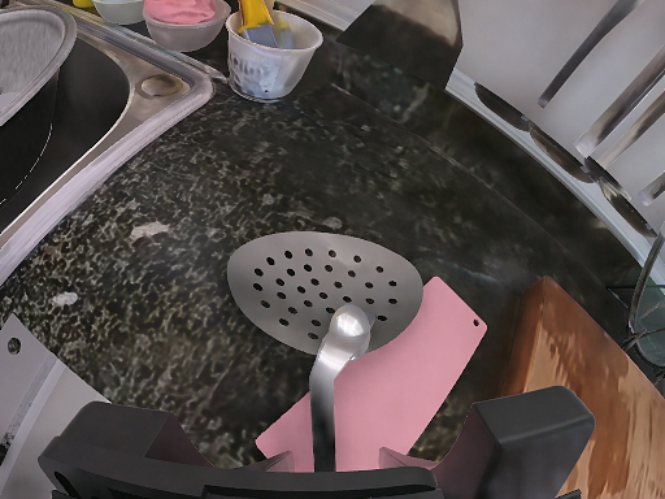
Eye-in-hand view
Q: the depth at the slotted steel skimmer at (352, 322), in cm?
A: 16.3
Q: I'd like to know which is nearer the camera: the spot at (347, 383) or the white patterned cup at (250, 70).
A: spot at (347, 383)
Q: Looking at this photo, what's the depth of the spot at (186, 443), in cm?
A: 5.0
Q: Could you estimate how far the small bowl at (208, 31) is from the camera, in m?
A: 0.269
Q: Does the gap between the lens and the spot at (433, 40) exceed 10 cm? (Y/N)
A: Y
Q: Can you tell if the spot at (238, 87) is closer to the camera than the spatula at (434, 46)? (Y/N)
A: N
